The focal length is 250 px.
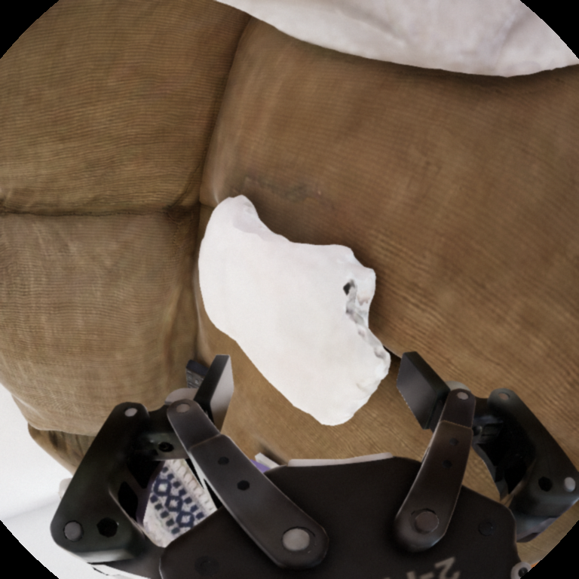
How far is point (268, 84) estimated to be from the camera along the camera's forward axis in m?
0.160

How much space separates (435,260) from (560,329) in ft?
0.266

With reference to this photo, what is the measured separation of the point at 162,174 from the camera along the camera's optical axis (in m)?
0.245

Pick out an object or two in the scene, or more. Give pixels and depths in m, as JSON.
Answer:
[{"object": "white cloth", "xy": [278, 310], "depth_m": 0.150}]

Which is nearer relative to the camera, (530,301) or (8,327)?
(530,301)

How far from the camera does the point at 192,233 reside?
1.002 ft

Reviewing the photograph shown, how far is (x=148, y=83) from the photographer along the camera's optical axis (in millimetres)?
157

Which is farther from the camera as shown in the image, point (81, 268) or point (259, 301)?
point (81, 268)

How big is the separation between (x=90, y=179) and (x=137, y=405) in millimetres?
256

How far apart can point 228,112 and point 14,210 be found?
0.949 ft

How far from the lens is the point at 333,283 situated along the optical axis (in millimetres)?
118

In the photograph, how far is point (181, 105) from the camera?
0.638ft

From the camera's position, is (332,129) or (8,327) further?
(8,327)

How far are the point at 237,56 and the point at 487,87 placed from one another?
0.231 m

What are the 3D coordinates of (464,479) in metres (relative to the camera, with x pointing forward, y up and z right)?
(0.127, -0.149, 0.138)

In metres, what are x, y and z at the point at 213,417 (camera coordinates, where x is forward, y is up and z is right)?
(0.085, -0.048, -0.028)

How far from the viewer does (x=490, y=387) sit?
0.114 metres

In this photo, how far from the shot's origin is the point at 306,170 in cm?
15.1
